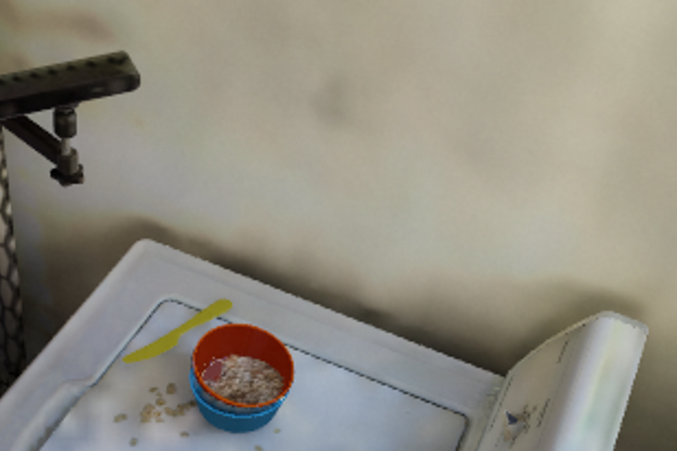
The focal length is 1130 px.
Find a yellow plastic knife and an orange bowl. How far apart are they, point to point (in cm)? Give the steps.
Yellow plastic knife: pixel (191, 322), depth ≈ 146.2 cm
Orange bowl: pixel (283, 364), depth ≈ 137.4 cm
Gap across the image ≈ 14.1 cm
Depth gap = 146.2 - 137.4 = 8.8 cm
Total distance = sqrt(gap across the image^2 + depth gap^2) = sqrt(14.1^2 + 8.8^2) = 16.6 cm
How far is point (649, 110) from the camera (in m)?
1.245
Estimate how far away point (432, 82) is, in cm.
131.4
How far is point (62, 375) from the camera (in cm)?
137.6
